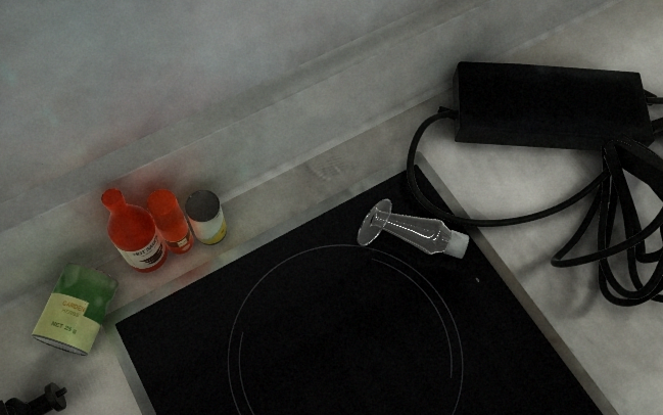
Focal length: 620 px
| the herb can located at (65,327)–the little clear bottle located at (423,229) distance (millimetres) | 274 |
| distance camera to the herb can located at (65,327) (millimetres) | 438 |
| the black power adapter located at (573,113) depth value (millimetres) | 550 |
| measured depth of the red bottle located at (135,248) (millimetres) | 450 |
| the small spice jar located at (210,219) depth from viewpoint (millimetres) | 468 |
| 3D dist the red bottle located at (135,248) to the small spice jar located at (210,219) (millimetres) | 58 |
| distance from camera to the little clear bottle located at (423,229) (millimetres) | 492 |
